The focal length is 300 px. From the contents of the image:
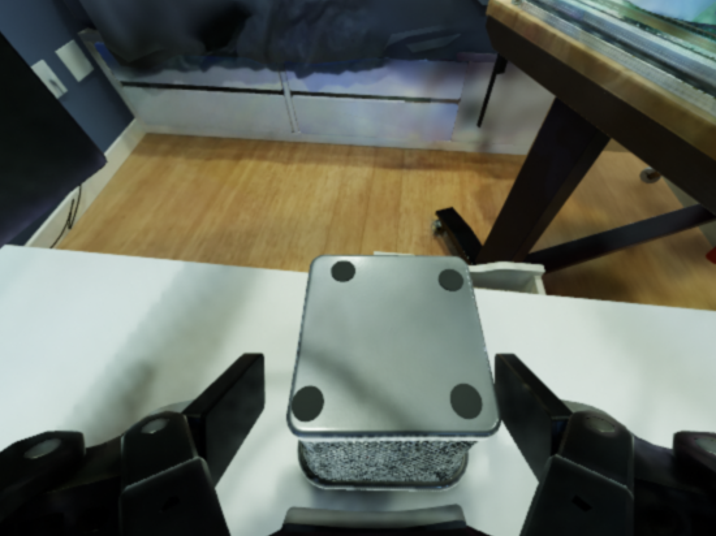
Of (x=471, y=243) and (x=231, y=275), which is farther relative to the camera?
(x=471, y=243)

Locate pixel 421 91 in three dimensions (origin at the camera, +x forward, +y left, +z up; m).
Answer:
(1.205, -0.286, 0.788)

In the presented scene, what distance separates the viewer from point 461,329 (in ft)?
0.366

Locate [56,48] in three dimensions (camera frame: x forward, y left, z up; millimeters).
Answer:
(1158, 1146, 863)

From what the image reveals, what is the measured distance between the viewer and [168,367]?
225 mm

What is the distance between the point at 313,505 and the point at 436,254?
1025mm

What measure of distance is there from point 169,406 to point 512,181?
1.527 metres

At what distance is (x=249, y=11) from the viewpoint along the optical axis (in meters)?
1.037

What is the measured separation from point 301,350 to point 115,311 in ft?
0.696

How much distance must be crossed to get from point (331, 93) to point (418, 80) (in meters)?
0.396

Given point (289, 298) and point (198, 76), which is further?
point (198, 76)

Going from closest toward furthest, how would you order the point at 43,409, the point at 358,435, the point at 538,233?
the point at 358,435 → the point at 43,409 → the point at 538,233

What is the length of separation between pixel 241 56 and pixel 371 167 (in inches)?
27.87

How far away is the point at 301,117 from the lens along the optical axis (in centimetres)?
139.5

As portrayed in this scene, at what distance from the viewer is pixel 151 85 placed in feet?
4.522

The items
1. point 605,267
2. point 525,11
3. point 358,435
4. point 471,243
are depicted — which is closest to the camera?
point 358,435

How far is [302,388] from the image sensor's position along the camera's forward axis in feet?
0.344

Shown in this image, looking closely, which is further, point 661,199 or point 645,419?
point 661,199

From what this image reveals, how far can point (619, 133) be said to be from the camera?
37.1cm

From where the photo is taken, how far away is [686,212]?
978 millimetres

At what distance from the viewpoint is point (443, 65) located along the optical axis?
1.102 meters

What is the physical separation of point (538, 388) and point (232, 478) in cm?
17.8

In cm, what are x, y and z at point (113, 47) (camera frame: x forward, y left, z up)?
(122.3, 99.5, 93.1)
